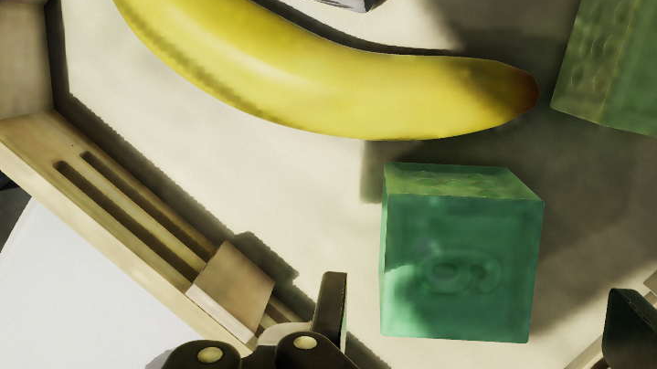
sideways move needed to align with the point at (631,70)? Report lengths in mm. Right: 56mm
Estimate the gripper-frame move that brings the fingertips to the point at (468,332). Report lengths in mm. Right: 6mm; down: 27mm; forward: 28mm
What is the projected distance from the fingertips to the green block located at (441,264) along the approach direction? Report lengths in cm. 2.9cm
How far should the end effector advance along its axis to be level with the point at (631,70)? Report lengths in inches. 1.2in
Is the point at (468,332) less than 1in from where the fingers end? No
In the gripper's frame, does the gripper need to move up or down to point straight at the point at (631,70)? Up
